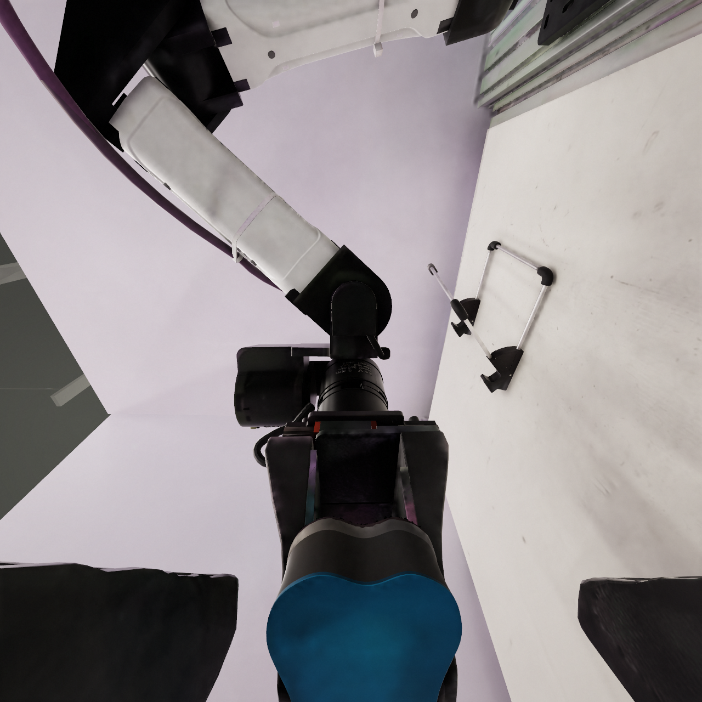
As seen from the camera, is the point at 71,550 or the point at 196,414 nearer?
the point at 71,550

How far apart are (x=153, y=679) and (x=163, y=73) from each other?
1.082 feet

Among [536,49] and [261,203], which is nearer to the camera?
[261,203]

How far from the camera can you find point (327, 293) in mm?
202

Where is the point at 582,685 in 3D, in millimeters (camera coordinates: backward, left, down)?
(-266, -225, 326)

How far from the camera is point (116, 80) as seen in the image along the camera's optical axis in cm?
17.9

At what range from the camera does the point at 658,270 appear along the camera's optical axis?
0.20 metres

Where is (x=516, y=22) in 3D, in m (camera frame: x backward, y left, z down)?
(-0.396, -0.240, -0.476)

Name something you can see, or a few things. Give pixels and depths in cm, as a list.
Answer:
- whiteboard stand (511, 357): 36.3 cm
- bone-shaped eraser (351, 609): 5.5 cm

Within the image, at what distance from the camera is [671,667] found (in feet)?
0.15

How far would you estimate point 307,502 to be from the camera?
0.320 ft

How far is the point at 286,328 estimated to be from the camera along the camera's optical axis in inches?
28.52

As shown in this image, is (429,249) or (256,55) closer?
(256,55)

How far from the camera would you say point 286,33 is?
0.679 feet

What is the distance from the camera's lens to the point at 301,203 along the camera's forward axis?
576mm

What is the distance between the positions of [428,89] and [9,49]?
711mm

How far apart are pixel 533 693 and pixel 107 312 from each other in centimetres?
105.6

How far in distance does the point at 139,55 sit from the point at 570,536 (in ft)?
1.78
